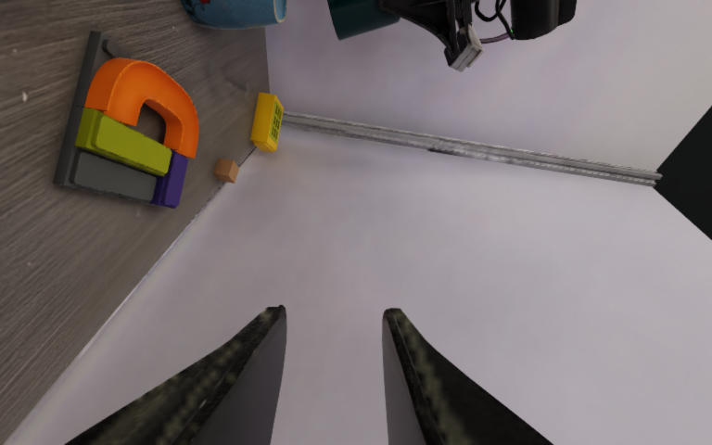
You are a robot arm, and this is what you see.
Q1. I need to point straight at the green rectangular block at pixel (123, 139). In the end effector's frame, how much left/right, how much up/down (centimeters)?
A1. Left by 19.6 centimeters; up by 9.8 centimeters

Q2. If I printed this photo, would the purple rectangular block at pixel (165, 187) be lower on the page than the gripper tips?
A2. No

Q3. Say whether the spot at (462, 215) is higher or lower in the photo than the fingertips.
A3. Higher

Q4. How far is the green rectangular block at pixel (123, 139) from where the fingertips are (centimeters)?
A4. 27.8 centimeters

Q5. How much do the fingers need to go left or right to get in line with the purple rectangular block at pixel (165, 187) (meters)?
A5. Left by 0.202 meters

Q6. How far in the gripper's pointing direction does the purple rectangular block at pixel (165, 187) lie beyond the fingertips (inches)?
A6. 9.3 inches

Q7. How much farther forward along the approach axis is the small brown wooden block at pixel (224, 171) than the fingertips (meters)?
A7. 0.379 meters

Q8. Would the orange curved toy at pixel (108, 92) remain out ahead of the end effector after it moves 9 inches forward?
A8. No

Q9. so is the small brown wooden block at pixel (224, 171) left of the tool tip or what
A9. Yes

